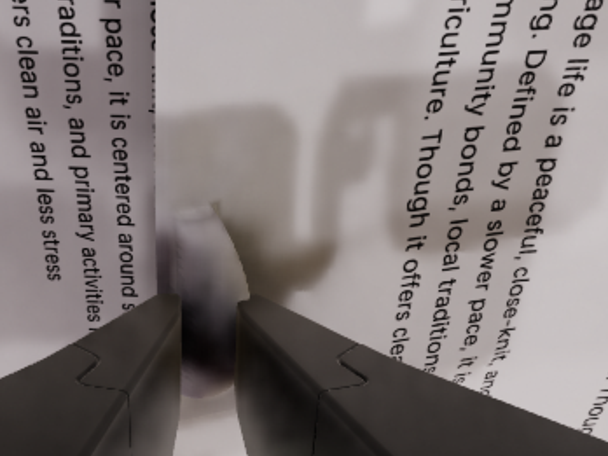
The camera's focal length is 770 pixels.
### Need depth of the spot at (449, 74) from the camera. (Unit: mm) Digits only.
135

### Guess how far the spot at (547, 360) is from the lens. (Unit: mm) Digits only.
176

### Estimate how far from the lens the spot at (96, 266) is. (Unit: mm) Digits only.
168

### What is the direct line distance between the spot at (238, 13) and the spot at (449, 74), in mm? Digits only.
40

